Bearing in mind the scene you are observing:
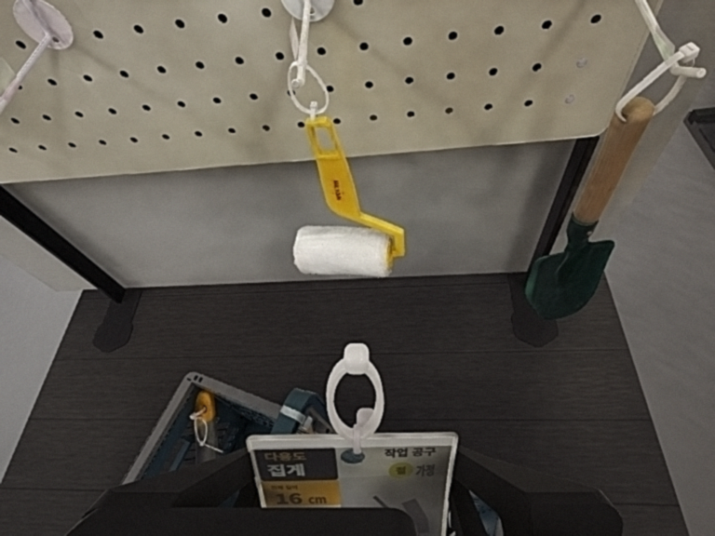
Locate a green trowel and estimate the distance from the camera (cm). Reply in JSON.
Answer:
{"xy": [582, 267], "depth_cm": 33.9}

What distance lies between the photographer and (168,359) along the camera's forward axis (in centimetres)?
57.9

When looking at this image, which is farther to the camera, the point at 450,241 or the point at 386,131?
the point at 450,241

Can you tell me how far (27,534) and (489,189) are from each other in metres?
0.642

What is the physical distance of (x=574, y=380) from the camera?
49.5 cm

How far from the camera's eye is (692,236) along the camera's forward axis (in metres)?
1.518

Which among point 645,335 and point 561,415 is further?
point 645,335

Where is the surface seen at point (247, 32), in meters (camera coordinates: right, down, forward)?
(-0.072, -0.154, 0.278)

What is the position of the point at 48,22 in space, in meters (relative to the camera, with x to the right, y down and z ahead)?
(-0.200, -0.159, 0.276)

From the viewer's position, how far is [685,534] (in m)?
0.407

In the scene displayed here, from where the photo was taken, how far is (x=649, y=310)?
1.398m

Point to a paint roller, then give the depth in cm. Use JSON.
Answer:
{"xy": [376, 243], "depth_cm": 33.5}

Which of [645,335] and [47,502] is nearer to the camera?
[47,502]

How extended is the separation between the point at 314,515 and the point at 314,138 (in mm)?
213

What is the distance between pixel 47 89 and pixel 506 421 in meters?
0.530

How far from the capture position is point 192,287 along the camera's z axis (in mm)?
639

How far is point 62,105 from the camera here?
0.333 m

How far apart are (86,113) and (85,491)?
43.1 cm

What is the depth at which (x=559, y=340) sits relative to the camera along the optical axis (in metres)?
0.522
